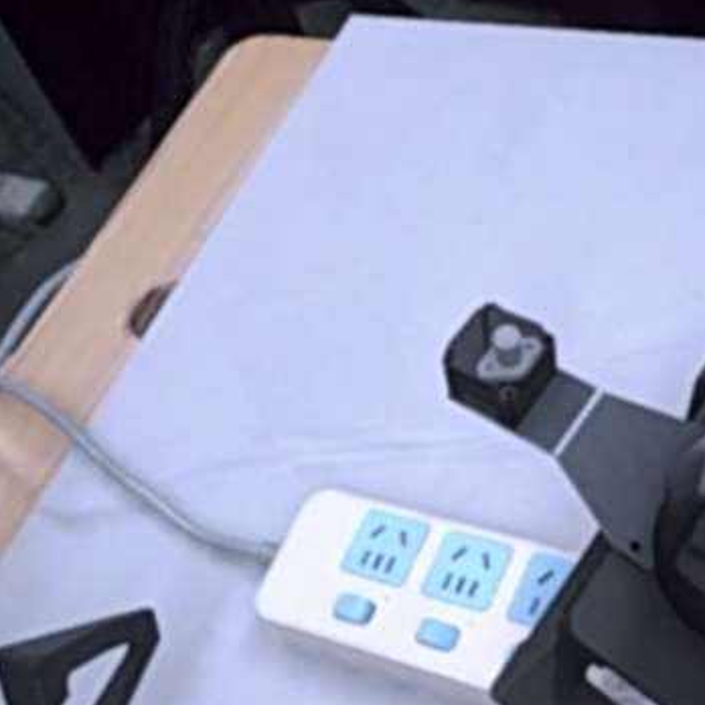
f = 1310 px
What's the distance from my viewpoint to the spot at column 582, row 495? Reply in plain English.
The spot at column 582, row 495 is at a depth of 374 millimetres.
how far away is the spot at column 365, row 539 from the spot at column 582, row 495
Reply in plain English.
The distance of the spot at column 582, row 495 from the spot at column 365, row 539 is about 236 millimetres.
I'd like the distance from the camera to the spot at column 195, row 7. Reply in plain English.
As far as I can tell, the spot at column 195, row 7 is 1762 millimetres from the camera.
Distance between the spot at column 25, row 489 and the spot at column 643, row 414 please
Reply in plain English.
Going straight from the spot at column 25, row 489 to the spot at column 643, row 414 covers 457 millimetres.
